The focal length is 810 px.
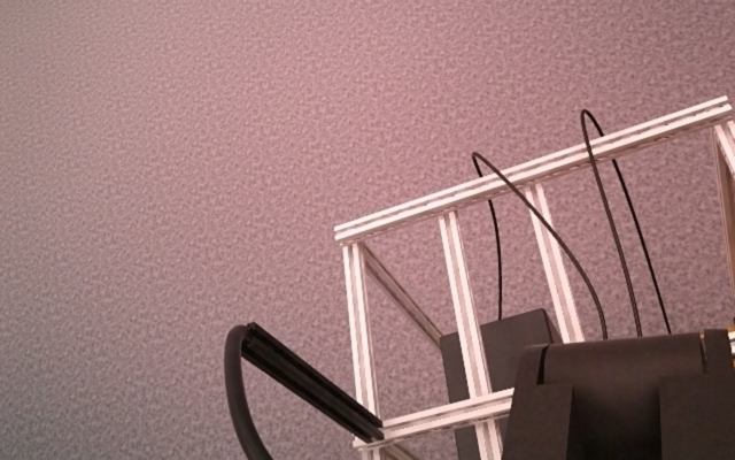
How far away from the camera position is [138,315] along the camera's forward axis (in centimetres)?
195.2

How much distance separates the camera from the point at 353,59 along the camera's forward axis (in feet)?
6.84

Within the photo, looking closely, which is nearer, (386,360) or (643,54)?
(386,360)

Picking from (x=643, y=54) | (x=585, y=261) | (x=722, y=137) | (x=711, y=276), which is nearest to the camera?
(x=722, y=137)

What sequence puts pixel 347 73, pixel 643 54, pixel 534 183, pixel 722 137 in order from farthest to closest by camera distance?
pixel 347 73 > pixel 643 54 > pixel 534 183 > pixel 722 137

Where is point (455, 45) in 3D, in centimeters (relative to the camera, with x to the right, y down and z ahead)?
(21.2, -44.4, 196.2)

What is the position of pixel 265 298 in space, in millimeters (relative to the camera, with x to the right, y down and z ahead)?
(-227, 153, 1818)

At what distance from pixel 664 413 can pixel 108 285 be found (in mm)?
1893

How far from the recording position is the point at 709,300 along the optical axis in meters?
1.41

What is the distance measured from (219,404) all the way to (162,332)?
0.27 metres

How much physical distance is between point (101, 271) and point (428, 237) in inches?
35.12

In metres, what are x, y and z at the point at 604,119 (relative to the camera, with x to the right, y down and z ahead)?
(0.490, -0.229, 1.683)

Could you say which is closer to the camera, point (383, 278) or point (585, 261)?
point (383, 278)

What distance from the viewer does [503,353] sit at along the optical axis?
113.7 cm

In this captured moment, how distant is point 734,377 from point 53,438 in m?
1.82

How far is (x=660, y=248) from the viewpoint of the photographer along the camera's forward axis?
1493 millimetres

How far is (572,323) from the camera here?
0.82m

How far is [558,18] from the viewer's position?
1.87 m

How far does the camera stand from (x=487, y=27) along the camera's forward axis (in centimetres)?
194.8

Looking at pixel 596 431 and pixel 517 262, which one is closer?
pixel 596 431

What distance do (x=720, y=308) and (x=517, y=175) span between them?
0.68 m

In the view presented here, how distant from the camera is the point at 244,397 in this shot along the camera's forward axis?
50.8 cm

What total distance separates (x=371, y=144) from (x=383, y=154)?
4.9 cm
